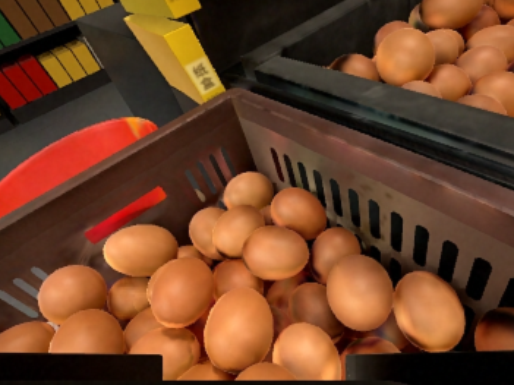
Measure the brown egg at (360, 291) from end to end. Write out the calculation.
Actual size: about 4.6 cm
Edge pixels: (360, 255), (360, 330)
Apparent size = 330 - 255 = 75 px
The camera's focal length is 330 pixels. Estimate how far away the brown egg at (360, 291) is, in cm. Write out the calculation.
Depth = focal length * actual size / apparent size = 330 * 4.6 / 75 = 20.2 cm
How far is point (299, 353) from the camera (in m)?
0.176
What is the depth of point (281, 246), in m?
0.219
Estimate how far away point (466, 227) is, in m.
0.169
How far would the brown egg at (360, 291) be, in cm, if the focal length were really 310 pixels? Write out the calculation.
Depth = focal length * actual size / apparent size = 310 * 4.6 / 75 = 19.0 cm
